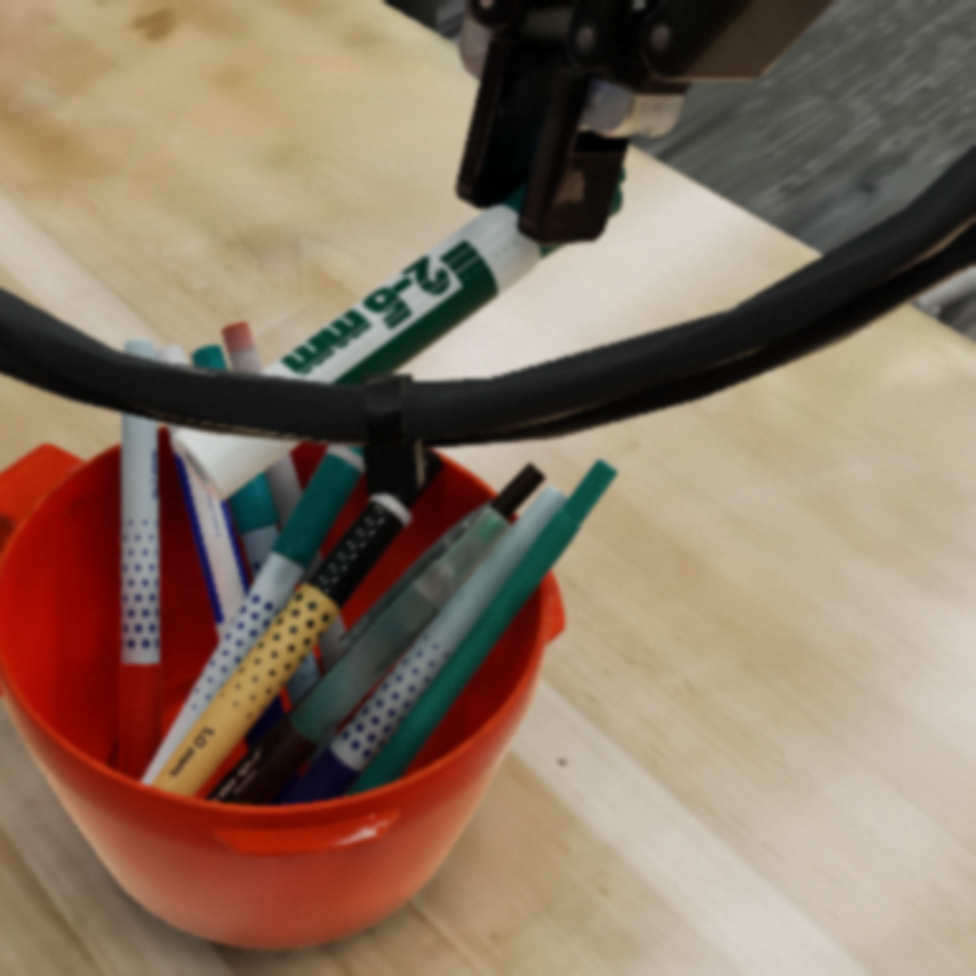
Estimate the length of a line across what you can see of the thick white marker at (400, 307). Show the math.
Actual size ≈ 1.7 cm
Endpoints: (383, 285), (429, 347)
Size in the image = √((429 - 383)² + (347 - 285)²) = 77 px
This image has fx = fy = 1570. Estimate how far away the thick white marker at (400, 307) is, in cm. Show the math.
Distance from the camera = focal length · actual size / size in the image = 1570 · 1.7 / 77 = 34.7 cm
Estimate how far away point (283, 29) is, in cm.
80.3
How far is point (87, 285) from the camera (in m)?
0.63
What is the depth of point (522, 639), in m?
0.40
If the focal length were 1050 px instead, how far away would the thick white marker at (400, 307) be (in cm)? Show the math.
Distance from the camera = focal length · actual size / size in the image = 1050 · 1.7 / 77 = 23.2 cm
